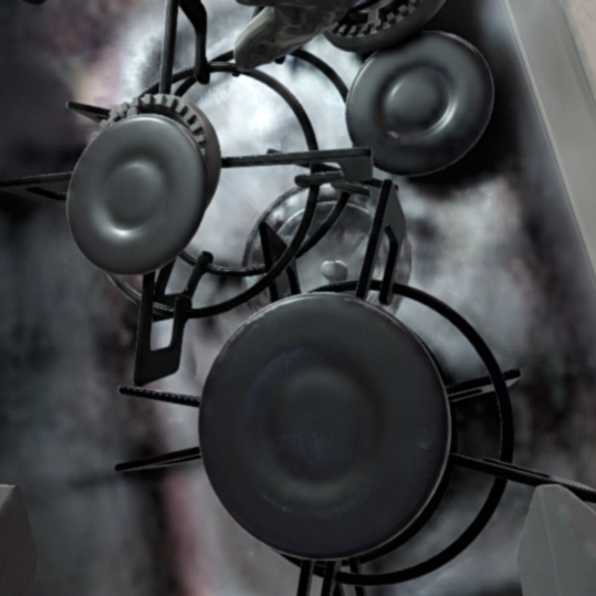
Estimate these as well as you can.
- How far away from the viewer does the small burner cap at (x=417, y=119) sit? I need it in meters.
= 0.383
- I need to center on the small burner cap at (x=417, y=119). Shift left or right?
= right
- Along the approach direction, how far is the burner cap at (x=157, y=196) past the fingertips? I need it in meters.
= 0.252
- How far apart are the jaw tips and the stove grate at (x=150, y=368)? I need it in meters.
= 0.275
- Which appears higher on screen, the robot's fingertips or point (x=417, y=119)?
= point (x=417, y=119)
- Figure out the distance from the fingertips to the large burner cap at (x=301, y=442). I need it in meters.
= 0.200
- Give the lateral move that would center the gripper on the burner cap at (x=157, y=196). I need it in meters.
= left 0.048
